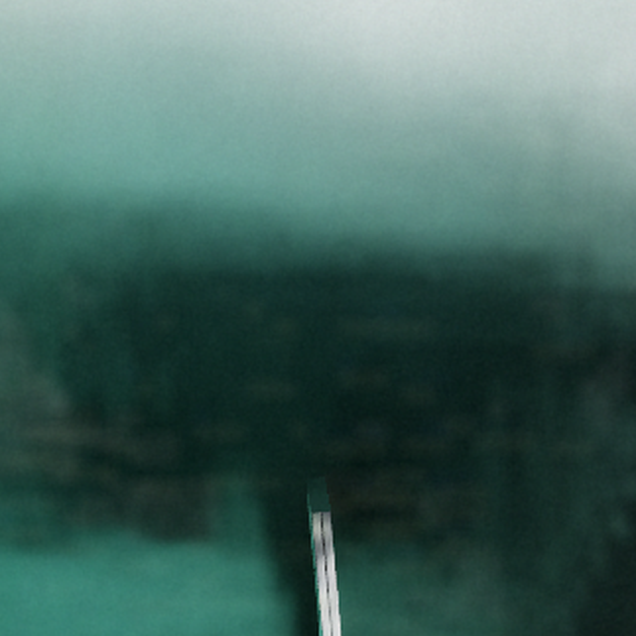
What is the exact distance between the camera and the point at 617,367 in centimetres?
13.0

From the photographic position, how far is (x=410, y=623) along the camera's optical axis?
0.463 feet

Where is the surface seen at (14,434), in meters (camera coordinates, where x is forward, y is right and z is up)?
(0.127, -0.034, -0.013)

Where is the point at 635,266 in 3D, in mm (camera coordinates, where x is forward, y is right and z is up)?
(125, 35, 5)

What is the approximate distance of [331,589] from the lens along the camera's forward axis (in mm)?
127

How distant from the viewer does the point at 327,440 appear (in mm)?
130

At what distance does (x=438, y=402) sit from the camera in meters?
0.13

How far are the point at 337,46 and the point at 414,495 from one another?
5.2 cm

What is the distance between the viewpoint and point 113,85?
0.372ft

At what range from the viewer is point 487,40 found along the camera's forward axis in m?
0.12

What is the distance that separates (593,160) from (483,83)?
15 millimetres

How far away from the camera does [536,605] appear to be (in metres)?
0.14

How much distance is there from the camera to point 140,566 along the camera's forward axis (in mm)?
135

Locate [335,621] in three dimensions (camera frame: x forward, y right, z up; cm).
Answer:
(12.9, 0.2, -3.5)
